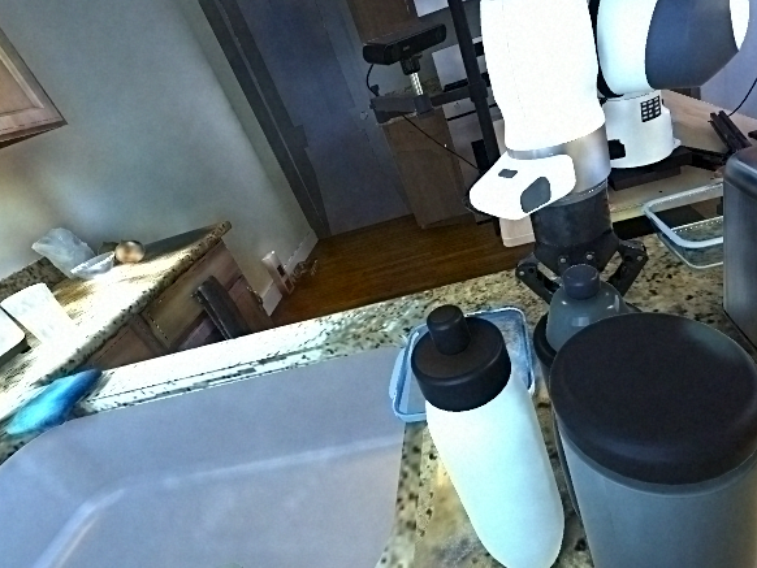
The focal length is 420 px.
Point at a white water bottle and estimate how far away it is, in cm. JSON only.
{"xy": [524, 489], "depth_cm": 26.5}
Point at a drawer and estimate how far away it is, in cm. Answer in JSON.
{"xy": [171, 309], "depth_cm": 132.7}
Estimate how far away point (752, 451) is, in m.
0.136
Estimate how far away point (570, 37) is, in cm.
31.1
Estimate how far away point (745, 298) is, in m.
0.408
